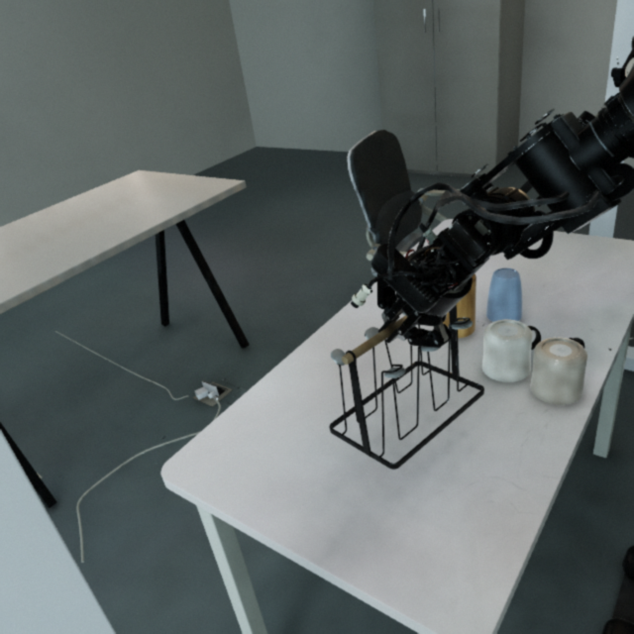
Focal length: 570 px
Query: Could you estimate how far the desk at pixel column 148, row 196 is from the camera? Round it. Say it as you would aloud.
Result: Two hundred thirty-four centimetres.
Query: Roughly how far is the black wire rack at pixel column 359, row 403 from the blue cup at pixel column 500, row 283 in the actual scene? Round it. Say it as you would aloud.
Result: Fifty-five centimetres.
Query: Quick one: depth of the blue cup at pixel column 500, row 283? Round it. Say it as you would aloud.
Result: One hundred twenty-one centimetres.
